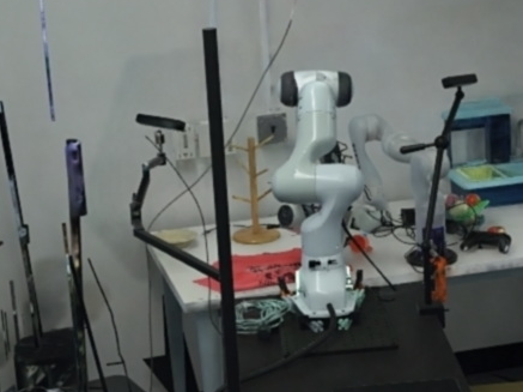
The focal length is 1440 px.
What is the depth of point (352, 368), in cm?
368.4
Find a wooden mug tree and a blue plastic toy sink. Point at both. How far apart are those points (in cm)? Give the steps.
Wooden mug tree: at (245, 237), depth ≈ 482.9 cm
Blue plastic toy sink: at (488, 113), depth ≈ 511.7 cm
Offset in the image plane ≈ 97.3 cm
Depth offset = 511.7 - 482.9 = 28.8 cm
Distance = √(offset in the image plane² + depth offset²) = √(97.3² + 28.8²) = 101.5 cm
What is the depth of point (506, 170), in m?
5.17
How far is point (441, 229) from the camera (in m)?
4.44
